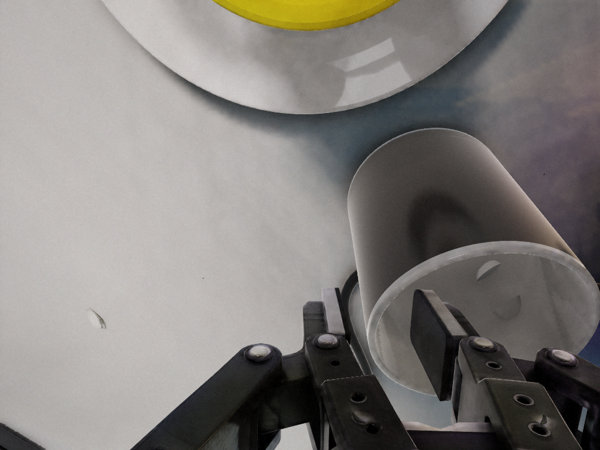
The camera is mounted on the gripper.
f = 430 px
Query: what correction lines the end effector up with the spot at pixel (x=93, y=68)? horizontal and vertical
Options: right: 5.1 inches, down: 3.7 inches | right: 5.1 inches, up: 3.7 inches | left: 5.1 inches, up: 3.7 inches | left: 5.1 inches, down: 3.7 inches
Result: left: 5.1 inches, up: 3.7 inches
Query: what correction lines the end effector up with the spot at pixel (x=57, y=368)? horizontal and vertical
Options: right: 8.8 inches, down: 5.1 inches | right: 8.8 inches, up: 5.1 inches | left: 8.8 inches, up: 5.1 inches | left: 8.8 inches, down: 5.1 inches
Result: left: 8.8 inches, down: 5.1 inches
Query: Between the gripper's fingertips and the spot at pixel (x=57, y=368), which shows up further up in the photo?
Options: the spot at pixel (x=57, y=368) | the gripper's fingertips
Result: the gripper's fingertips
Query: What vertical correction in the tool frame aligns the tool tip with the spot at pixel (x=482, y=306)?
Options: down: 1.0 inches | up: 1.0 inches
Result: down: 1.0 inches
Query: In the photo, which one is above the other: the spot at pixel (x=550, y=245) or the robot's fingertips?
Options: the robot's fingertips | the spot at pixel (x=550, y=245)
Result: the spot at pixel (x=550, y=245)
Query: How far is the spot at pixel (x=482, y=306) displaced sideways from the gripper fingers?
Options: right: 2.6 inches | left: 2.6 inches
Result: right: 2.6 inches
